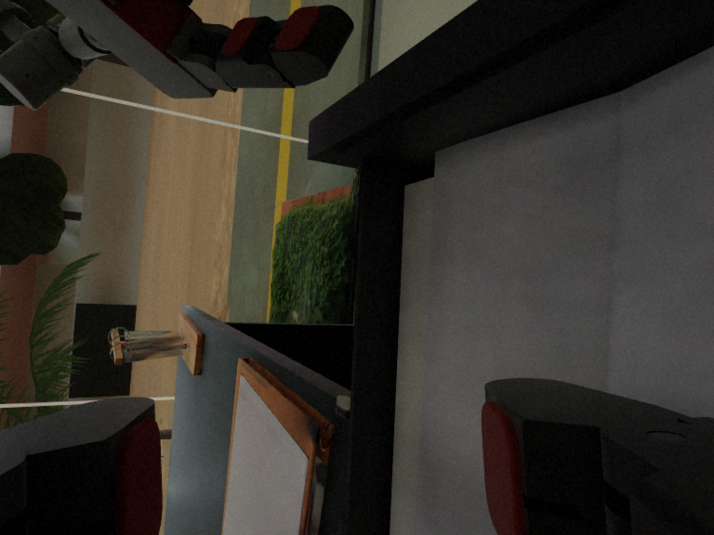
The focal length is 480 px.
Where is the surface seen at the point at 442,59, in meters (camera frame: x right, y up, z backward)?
(0.035, 0.086, -0.201)

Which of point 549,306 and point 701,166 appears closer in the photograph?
point 701,166

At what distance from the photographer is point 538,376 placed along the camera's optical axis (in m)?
0.21

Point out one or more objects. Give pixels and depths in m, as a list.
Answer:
- orange brown folder (275, 396): 0.490 m
- paper sheet (277, 494): 0.464 m
- wooden stand (190, 336): 0.901 m

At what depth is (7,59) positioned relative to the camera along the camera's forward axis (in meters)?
0.53

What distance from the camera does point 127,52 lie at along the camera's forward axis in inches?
18.10

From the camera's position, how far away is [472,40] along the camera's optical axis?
0.611ft

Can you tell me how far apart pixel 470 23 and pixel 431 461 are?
213mm

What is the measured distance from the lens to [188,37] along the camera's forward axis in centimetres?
41.9

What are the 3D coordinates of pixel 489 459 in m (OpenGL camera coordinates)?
(0.036, -0.053, -0.133)

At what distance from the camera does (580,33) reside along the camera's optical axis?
15.3 centimetres

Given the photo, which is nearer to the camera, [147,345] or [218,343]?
[218,343]

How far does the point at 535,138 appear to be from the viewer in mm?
218

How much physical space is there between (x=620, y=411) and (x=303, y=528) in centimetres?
37.1

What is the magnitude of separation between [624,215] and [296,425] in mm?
345

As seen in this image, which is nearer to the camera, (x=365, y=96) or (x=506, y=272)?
(x=506, y=272)

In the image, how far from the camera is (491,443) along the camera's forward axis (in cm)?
13.0

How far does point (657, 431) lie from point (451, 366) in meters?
0.16
